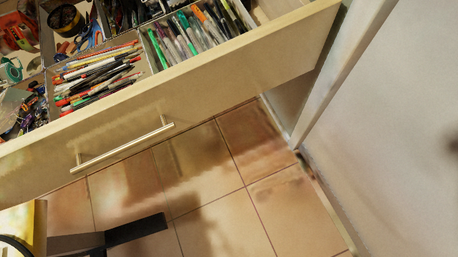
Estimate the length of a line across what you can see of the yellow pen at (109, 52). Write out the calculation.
Actual span: about 15.7 cm
Opposite edges: (66, 65), (133, 46)
Span in the image = sqrt((133 - 66)^2 + (65 - 46)^2) = 70 px
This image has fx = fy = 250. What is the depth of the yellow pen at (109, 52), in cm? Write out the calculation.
Depth = focal length * actual span / span in the image = 250 * 15.7 / 70 = 56.1 cm
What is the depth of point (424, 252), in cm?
50.7
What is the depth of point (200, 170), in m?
1.161
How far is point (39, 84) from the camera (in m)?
0.572
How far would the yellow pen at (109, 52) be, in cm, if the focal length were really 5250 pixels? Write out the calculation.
Depth = focal length * actual span / span in the image = 5250 * 15.7 / 70 = 1177.5 cm
